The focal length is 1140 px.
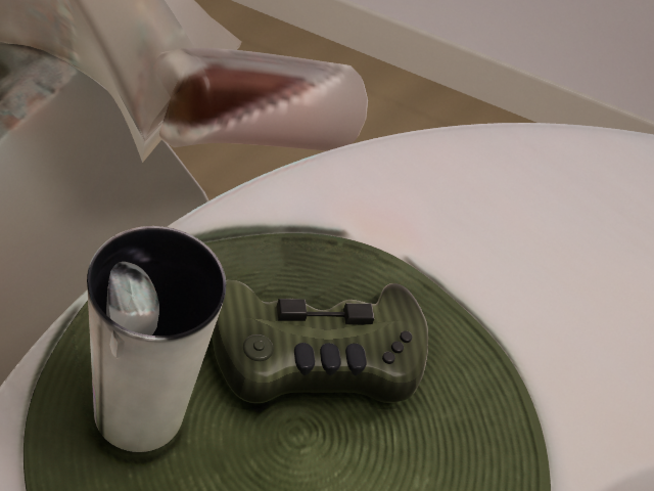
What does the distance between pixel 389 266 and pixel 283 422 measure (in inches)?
6.89

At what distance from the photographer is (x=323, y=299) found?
2.936 feet

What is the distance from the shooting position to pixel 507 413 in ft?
2.835

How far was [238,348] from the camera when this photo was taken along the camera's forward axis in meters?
0.805

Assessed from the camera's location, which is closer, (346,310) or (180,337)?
(180,337)

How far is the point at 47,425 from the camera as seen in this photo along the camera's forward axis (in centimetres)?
78.3

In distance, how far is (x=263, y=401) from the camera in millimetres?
814

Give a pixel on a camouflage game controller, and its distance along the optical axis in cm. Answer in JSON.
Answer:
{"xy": [265, 331], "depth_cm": 81.7}

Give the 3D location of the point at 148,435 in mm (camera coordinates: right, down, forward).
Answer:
(-120, 127, 762)

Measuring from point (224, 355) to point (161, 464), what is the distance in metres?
0.087

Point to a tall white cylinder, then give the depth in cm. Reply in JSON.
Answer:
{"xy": [139, 305], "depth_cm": 67.3}

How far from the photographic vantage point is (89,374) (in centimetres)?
81.3

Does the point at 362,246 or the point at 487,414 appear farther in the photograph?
the point at 362,246

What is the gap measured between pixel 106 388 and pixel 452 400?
0.274 meters

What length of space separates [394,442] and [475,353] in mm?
109

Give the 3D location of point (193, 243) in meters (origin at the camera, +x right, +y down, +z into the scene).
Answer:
(-0.083, -0.001, 0.705)

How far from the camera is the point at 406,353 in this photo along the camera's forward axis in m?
0.831

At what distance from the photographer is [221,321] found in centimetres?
81.8

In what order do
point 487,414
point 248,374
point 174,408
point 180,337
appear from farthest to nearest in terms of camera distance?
point 487,414, point 248,374, point 174,408, point 180,337
